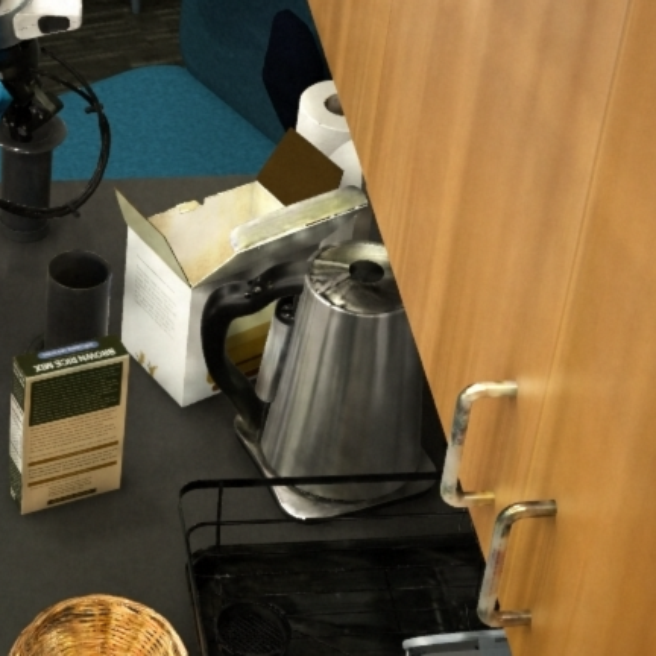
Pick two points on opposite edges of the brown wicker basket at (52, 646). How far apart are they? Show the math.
Actual size ≈ 12.5 cm
Edges: (29, 624), (171, 624)
Size in pixels = 171 - 29 = 142 px
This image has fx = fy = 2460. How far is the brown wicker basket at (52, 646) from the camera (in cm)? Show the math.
Depth = focal length * actual size / size in pixels = 2460 * 12.5 / 142 = 216.5 cm
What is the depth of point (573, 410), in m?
1.430
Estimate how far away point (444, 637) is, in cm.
205.1
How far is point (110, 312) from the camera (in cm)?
257.8
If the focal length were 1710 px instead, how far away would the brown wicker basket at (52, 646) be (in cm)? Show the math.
Depth = focal length * actual size / size in pixels = 1710 * 12.5 / 142 = 150.5 cm
